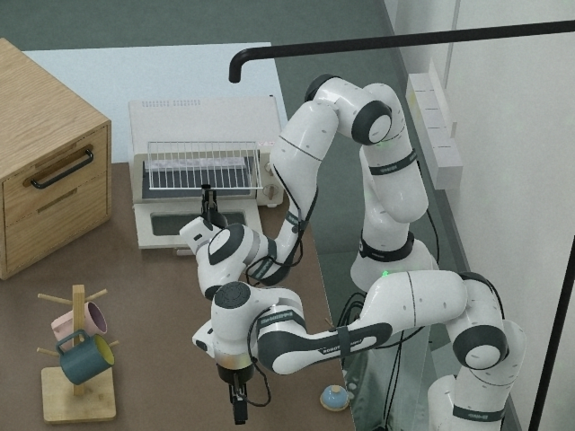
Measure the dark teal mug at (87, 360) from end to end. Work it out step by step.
Actual span: about 10.7 cm
Opposite edges: (71, 333), (96, 376)
Span in pixels = sqrt((96 - 71)^2 + (376 - 333)^2) = 50 px
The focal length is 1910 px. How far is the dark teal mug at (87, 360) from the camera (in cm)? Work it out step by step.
Depth = focal length * actual span / span in pixels = 1910 * 10.7 / 50 = 408.7 cm
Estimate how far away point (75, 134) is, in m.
4.439
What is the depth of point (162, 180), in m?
4.780
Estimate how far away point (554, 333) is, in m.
4.458
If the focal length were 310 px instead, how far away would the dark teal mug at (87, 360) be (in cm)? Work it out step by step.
Depth = focal length * actual span / span in pixels = 310 * 10.7 / 50 = 66.3 cm
